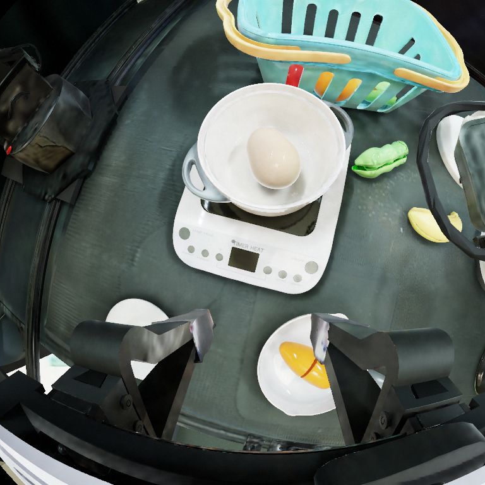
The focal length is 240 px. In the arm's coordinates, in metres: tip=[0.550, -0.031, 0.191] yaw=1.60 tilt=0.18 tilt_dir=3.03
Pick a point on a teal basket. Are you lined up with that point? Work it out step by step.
Teal basket: pixel (405, 23)
Spot straight below the gripper: (262, 295)
Offset right in the picture ~ 0.195 m
Offset up in the picture ~ 0.351 m
Picture right, in the arm's axes = (cos(yaw), sin(yaw)) = (cos(1.60), sin(1.60)) = (-0.029, 1.000)
Picture up, in the arm's axes = (-sin(yaw), cos(yaw)) = (-1.000, -0.029)
Move = offset right * picture right + offset up * picture up = 0.195 * (-0.029, 1.000) + 0.351 * (-1.000, -0.029) = (-0.357, 0.185) m
Goal = tip + move = (0.550, -0.031) + (-0.357, 0.185) = (0.193, 0.154) m
Distance to move = sqrt((-0.357)**2 + 0.185**2) = 0.402 m
Lined up (within 0.02 m)? 0.402 >= 0.02, so no
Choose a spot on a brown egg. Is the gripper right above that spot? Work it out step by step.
Brown egg: pixel (275, 170)
Spot straight below the gripper: (262, 295)
Offset right in the picture ~ 0.010 m
Offset up in the picture ~ 0.106 m
Picture right, in the arm's axes = (cos(yaw), sin(yaw)) = (cos(1.60), sin(1.60)) = (-0.029, 1.000)
Picture up, in the arm's axes = (-sin(yaw), cos(yaw)) = (-1.000, -0.029)
Move = offset right * picture right + offset up * picture up = 0.010 * (-0.029, 1.000) + 0.106 * (-1.000, -0.029) = (-0.106, 0.007) m
Goal = tip + move = (0.550, -0.031) + (-0.106, 0.007) = (0.444, -0.024) m
Distance to move = sqrt((-0.106)**2 + 0.007**2) = 0.106 m
Lined up (within 0.02 m)? 0.106 >= 0.02, so no
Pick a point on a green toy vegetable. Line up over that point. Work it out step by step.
Green toy vegetable: pixel (374, 174)
Spot straight below the gripper: (262, 295)
Offset right in the picture ~ 0.127 m
Offset up in the picture ~ 0.131 m
Picture right, in the arm's axes = (cos(yaw), sin(yaw)) = (cos(1.60), sin(1.60)) = (-0.029, 1.000)
Picture up, in the arm's axes = (-sin(yaw), cos(yaw)) = (-1.000, -0.029)
Move = offset right * picture right + offset up * picture up = 0.127 * (-0.029, 1.000) + 0.131 * (-1.000, -0.029) = (-0.135, 0.123) m
Goal = tip + move = (0.550, -0.031) + (-0.135, 0.123) = (0.415, 0.092) m
Distance to move = sqrt((-0.135)**2 + 0.123**2) = 0.183 m
Lined up already (within 0.02 m)? 0.183 >= 0.02, so no
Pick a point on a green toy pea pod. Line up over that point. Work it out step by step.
Green toy pea pod: pixel (396, 152)
Spot straight below the gripper: (262, 295)
Offset right in the picture ~ 0.157 m
Offset up in the picture ~ 0.159 m
Picture right, in the arm's axes = (cos(yaw), sin(yaw)) = (cos(1.60), sin(1.60)) = (-0.029, 1.000)
Picture up, in the arm's axes = (-sin(yaw), cos(yaw)) = (-1.000, -0.029)
Move = offset right * picture right + offset up * picture up = 0.157 * (-0.029, 1.000) + 0.159 * (-1.000, -0.029) = (-0.164, 0.152) m
Goal = tip + move = (0.550, -0.031) + (-0.164, 0.152) = (0.386, 0.121) m
Distance to move = sqrt((-0.164)**2 + 0.152**2) = 0.224 m
Lined up already (within 0.02 m)? 0.224 >= 0.02, so no
